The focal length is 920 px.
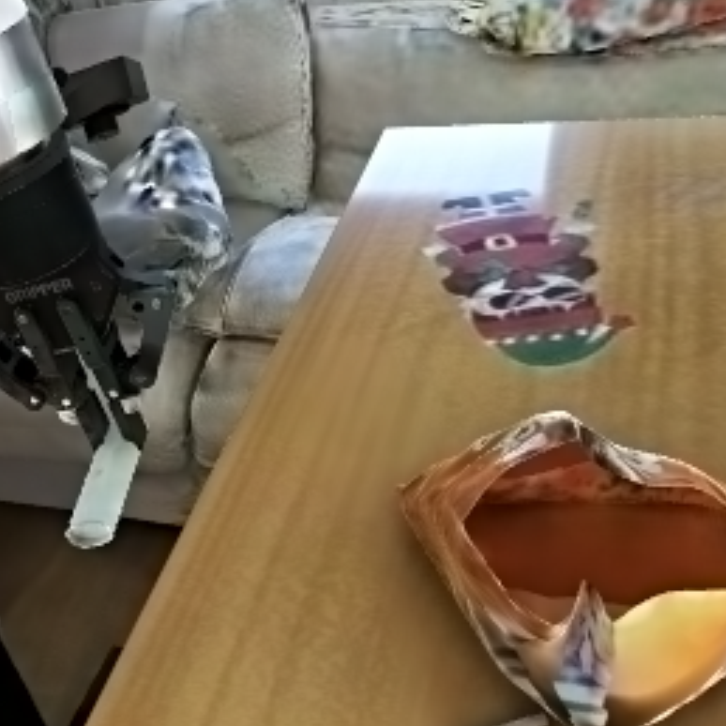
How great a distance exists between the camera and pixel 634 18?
65.01 inches

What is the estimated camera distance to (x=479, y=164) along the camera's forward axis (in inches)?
23.86

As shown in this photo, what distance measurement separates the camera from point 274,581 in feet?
1.125

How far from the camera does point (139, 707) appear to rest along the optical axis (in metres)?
0.297

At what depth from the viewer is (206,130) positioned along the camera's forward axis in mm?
1834

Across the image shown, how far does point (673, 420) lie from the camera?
1.334ft

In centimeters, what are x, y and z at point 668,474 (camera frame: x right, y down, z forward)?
(8.0, 3.3, 27.6)

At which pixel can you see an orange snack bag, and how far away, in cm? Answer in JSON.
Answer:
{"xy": [640, 572], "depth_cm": 34.1}

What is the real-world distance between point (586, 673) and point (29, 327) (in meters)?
0.326

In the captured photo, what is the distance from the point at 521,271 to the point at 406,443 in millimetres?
141

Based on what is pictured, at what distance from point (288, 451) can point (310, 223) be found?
1.288 meters

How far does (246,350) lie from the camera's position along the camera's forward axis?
57.80 inches

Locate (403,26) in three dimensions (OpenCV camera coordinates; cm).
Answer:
(4.8, -58.3, 180.9)

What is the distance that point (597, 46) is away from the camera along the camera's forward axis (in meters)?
1.668
